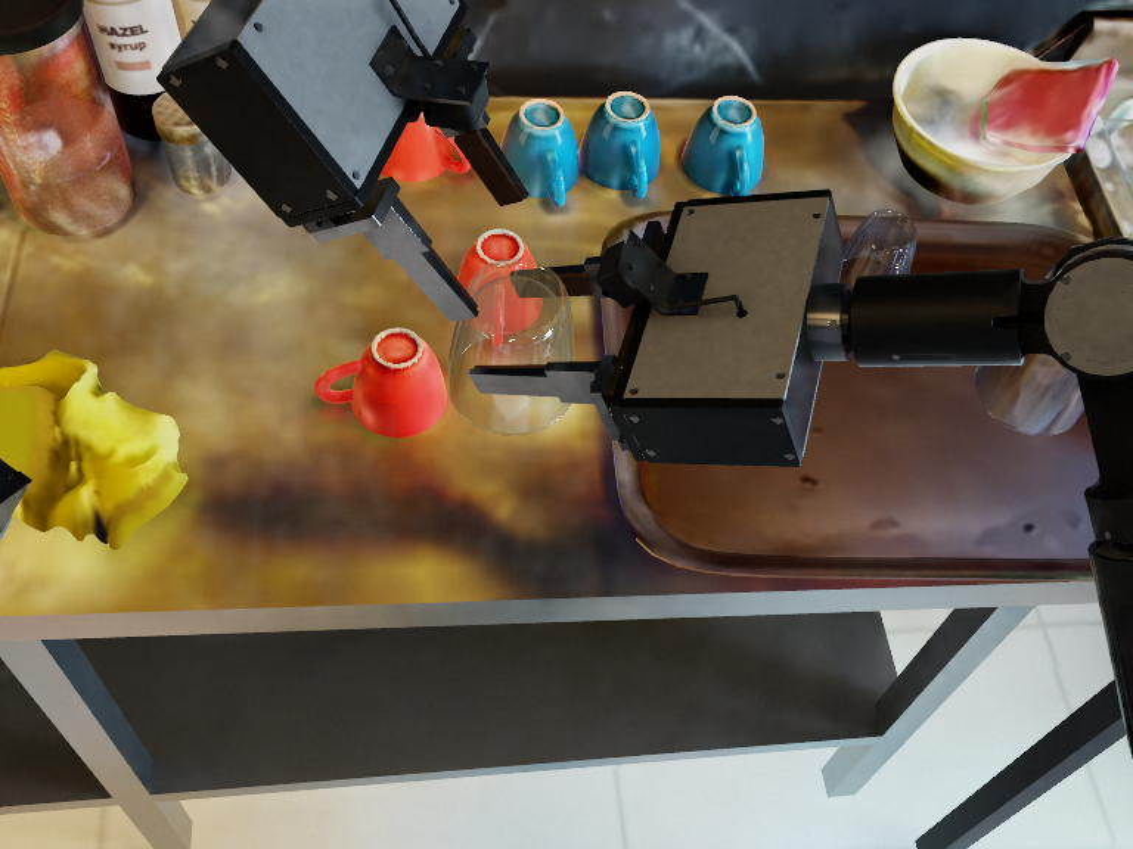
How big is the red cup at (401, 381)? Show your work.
True size ≈ 6.8 cm
Edge pixels: (355, 415), (436, 358)
Apparent size = sqrt((436 - 355)^2 + (415 - 358)^2) = 99 px
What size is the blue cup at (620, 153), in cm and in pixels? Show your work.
True size ≈ 7.5 cm
Edge pixels: (608, 188), (641, 95)
Apparent size = sqrt((641 - 608)^2 + (188 - 95)^2) = 99 px
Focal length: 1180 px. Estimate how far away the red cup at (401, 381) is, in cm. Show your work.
Depth = focal length * true size / apparent size = 1180 * 6.8 / 99 = 81.1 cm
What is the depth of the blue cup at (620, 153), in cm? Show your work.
Depth = focal length * true size / apparent size = 1180 * 7.5 / 99 = 89.4 cm
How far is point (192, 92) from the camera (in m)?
0.460
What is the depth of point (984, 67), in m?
0.981
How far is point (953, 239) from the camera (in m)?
0.913
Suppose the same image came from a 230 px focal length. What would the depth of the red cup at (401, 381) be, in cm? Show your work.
Depth = focal length * true size / apparent size = 230 * 6.8 / 99 = 15.8 cm
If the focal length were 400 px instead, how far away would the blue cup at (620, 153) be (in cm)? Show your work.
Depth = focal length * true size / apparent size = 400 * 7.5 / 99 = 30.3 cm
